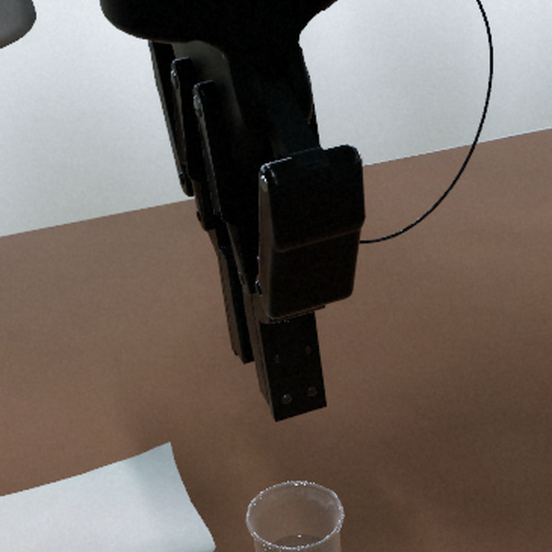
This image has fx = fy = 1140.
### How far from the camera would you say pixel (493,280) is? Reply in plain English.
Roughly 26.3 in.

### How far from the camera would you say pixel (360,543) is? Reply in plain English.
Roughly 19.6 in.

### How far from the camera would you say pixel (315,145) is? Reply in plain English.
Roughly 12.1 in.

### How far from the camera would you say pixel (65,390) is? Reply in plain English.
Roughly 24.0 in.

